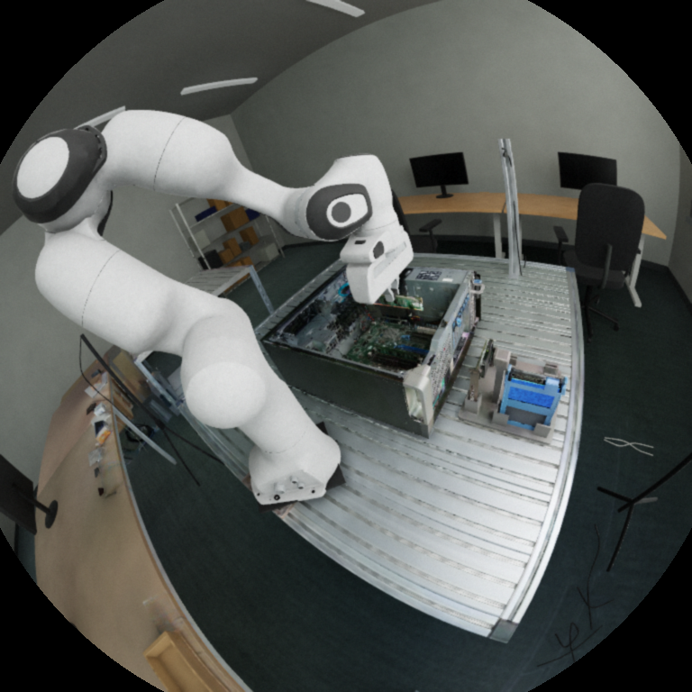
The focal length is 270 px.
Is the hard drive at <530, 400> or the gpu at <482, 363> the nearer one? Use a full sentence.

Depth-wise, of the hard drive at <530, 400> and the gpu at <482, 363>, the nearer is the hard drive.

Camera-wise, the point at <265, 603> or the point at <374, 210>, which is closer? Use a full sentence.

For the point at <265, 603> versus the point at <374, 210>, closer to the camera is the point at <374, 210>.

Given the point at <157, 188> and the point at <571, 335>, return the one closer to the camera. Use a full sentence.

Of the point at <157, 188> and the point at <571, 335>, the shallower in depth is the point at <157, 188>.

Camera-to-point at <323, 448> range? Use a full sentence.

Relative to the camera, the point at <323, 448> sits at a depth of 501 millimeters.

Tell me the distance from the camera to the point at <516, 281>. Use a full sentence.

The point at <516, 281> is at a depth of 835 millimeters.

How far off is the point at <261, 622> from whoever took this picture? Use a full sentence.

The distance from the camera to the point at <261, 622> is 776 millimeters.

